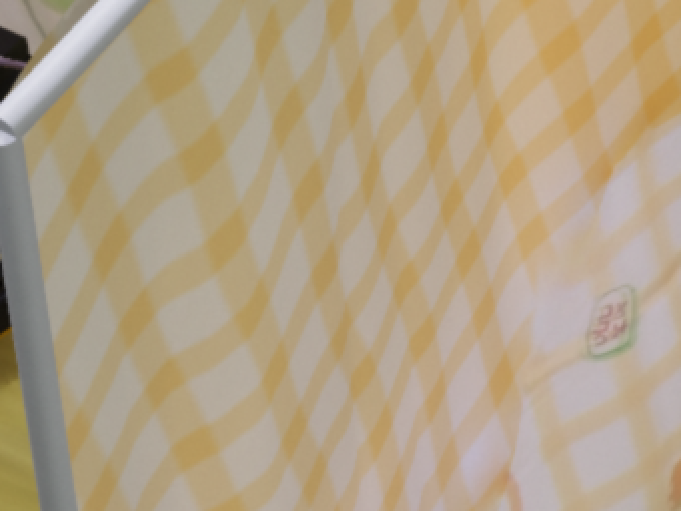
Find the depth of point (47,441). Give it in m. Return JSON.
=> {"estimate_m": 3.14}
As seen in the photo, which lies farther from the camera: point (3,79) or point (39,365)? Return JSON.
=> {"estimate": "point (3,79)"}
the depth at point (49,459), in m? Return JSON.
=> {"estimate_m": 3.15}
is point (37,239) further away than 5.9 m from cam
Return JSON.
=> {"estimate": false}
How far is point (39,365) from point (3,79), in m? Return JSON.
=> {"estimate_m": 1.22}
